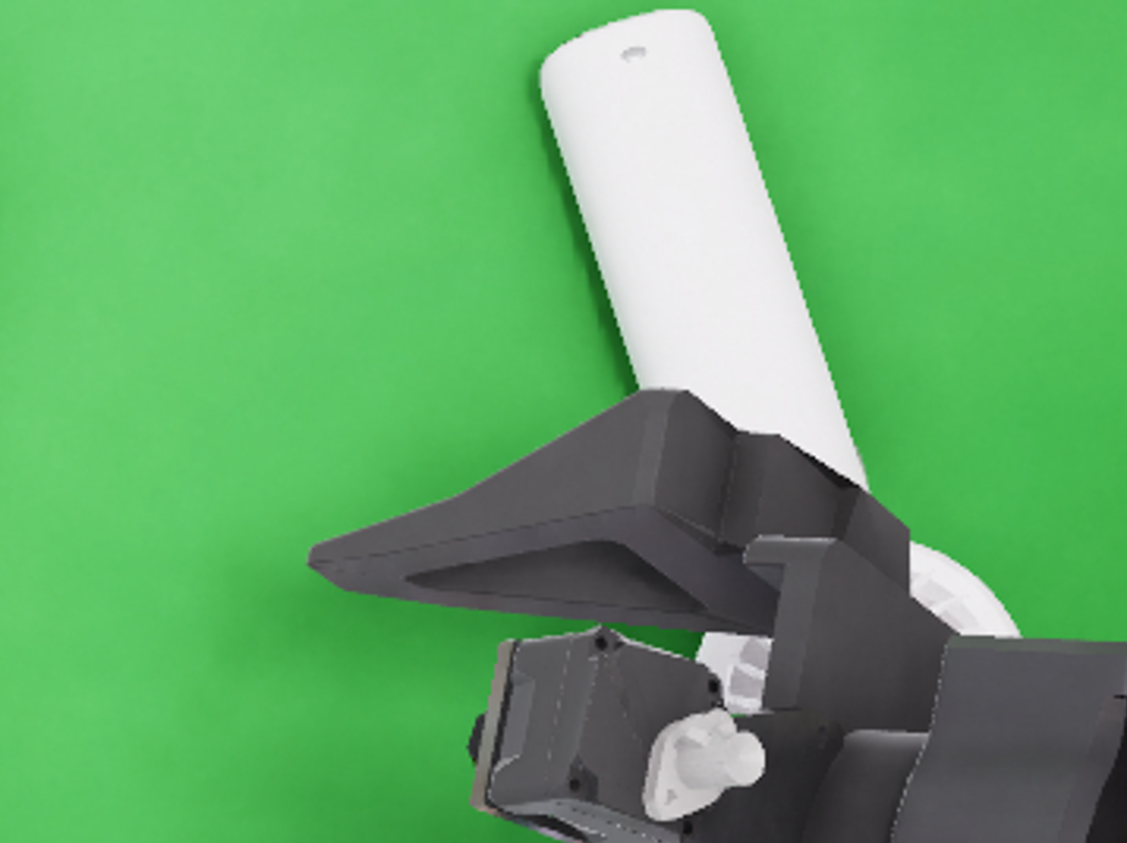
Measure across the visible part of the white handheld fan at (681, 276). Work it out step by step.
Physical size ≈ 3.0 cm
Opposite edges: (610, 301), (783, 241)
Size in the image = √((783 − 610)² + (301 − 241)²) = 183 px
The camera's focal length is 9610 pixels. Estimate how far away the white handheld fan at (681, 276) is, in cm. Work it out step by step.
Distance from the camera = focal length × physical size / size in the image = 9610 × 3.0 / 183 = 157.5 cm
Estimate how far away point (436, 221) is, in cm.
163.3
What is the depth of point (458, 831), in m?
1.61
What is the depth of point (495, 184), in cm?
163.4
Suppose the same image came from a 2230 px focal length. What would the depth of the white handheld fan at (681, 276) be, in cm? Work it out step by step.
Distance from the camera = focal length × physical size / size in the image = 2230 × 3.0 / 183 = 36.6 cm
